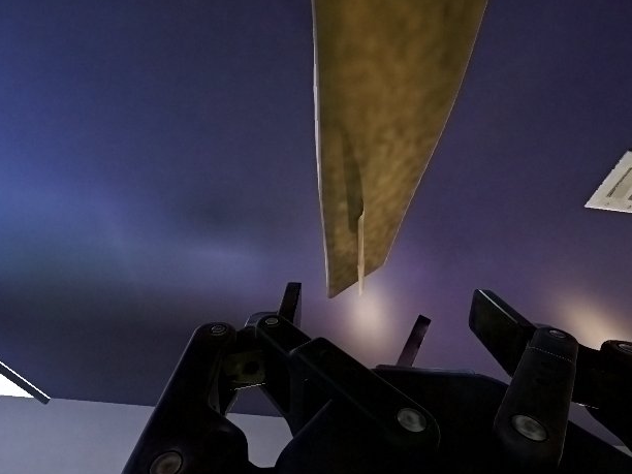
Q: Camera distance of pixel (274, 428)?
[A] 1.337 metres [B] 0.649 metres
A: A
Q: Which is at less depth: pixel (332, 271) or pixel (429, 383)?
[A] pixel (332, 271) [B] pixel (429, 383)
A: B
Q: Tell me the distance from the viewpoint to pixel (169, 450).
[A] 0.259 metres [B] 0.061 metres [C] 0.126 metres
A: B
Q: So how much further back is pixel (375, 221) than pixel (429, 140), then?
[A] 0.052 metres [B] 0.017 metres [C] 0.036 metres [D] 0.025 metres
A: C
